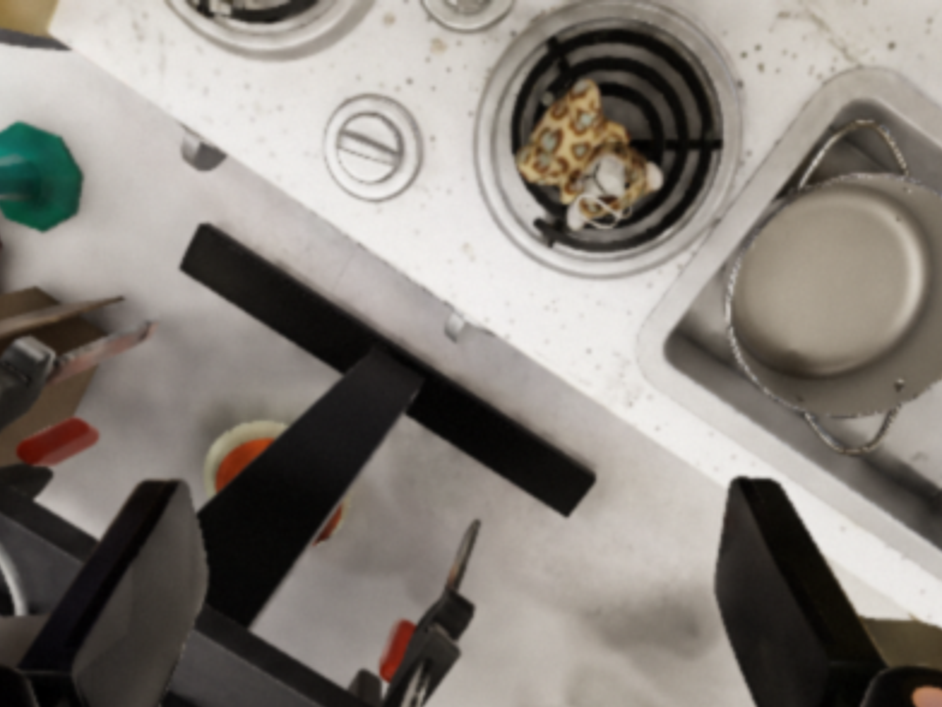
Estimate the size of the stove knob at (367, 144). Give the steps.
Physical size ≈ 3.5 cm
Edges: (345, 122), (395, 172)
Apparent size = sqrt((395 - 345)^2 + (172 - 122)^2) = 71 px
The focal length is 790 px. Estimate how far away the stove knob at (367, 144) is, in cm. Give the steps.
Depth = focal length * physical size / apparent size = 790 * 3.5 / 71 = 38.9 cm
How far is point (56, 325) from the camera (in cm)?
103.9
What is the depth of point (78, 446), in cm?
53.3
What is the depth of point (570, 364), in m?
0.442
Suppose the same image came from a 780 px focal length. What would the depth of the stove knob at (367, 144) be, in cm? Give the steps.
Depth = focal length * physical size / apparent size = 780 * 3.5 / 71 = 38.5 cm
